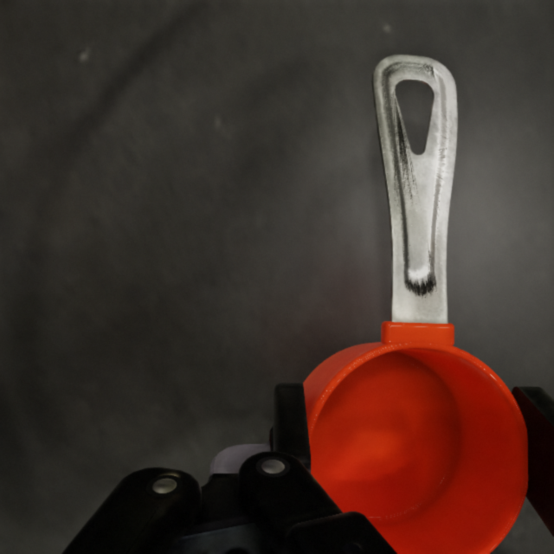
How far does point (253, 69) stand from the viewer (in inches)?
7.57

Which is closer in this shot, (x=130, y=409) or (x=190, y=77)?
(x=190, y=77)

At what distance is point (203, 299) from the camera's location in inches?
8.15

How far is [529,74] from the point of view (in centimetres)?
19.4

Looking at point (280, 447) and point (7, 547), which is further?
point (7, 547)

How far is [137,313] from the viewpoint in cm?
20.8

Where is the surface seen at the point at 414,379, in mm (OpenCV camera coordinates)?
(38, 28, 183)

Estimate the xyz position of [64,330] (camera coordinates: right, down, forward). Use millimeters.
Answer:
(-67, 17, 208)

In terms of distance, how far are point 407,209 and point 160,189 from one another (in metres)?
0.080

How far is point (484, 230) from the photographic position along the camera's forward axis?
0.668ft

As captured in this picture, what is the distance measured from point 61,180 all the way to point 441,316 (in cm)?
11.9

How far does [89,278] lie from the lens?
205 mm

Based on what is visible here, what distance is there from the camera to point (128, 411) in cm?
21.5

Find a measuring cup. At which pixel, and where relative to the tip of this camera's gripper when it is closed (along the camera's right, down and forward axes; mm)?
[385,419], offset (-2, 5, 16)

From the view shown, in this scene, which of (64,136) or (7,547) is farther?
(7,547)

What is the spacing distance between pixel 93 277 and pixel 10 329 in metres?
0.032

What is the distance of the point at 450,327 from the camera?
151 millimetres

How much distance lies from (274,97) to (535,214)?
0.087m
